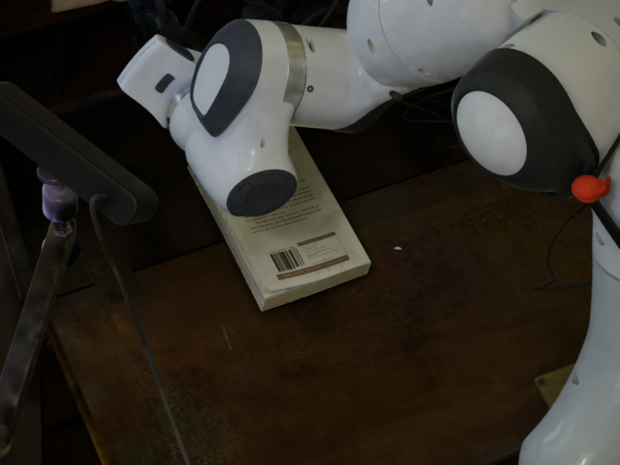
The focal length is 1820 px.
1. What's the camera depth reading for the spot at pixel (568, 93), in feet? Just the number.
4.3
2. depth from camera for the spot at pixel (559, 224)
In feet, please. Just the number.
6.7
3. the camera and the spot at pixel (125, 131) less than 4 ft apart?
Nope.
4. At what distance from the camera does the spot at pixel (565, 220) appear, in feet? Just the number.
6.7
